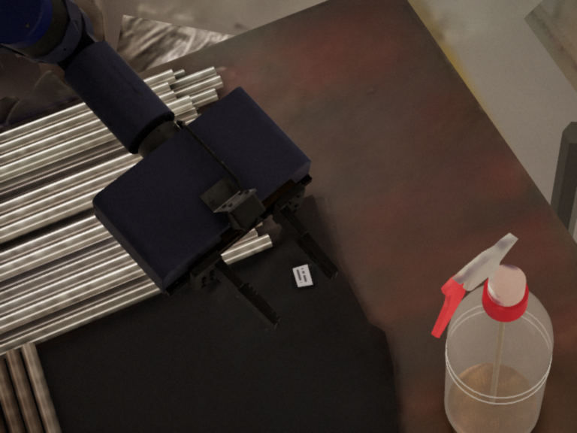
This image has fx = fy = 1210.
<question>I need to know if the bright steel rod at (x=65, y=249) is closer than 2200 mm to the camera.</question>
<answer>Yes</answer>
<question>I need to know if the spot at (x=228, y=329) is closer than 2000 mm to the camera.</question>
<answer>Yes</answer>
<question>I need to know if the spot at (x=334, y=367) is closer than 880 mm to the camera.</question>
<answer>No</answer>
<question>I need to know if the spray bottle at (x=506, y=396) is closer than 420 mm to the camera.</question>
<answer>No</answer>
